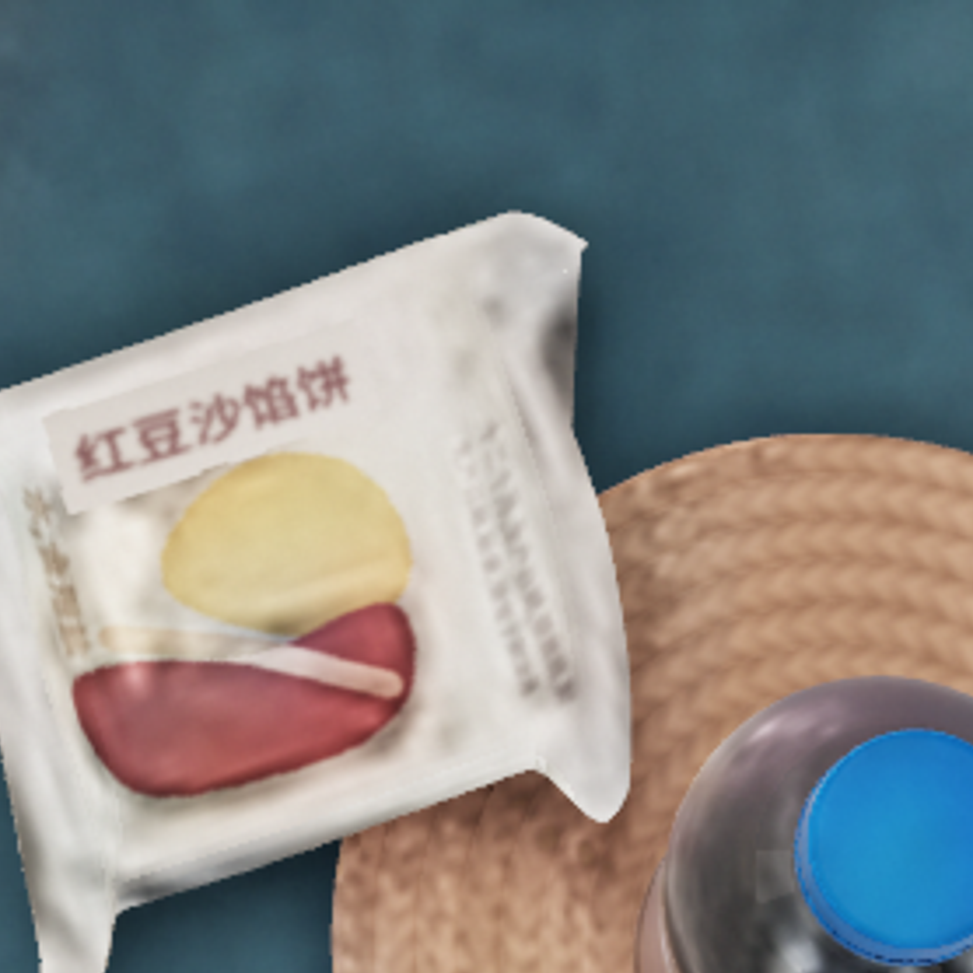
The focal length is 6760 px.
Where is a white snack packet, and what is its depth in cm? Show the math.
Position in the image: (187, 673)
Edges: (226, 315), (371, 825)
Size in the image = √((371 - 226)² + (825 - 315)²) = 530 px
Physical size ≈ 8.0 cm
Depth = focal length × physical size / size in the image = 6760 × 8.0 / 530 = 102.0 cm
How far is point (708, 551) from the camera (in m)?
1.035
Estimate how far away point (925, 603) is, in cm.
103.6
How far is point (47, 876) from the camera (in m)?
1.010
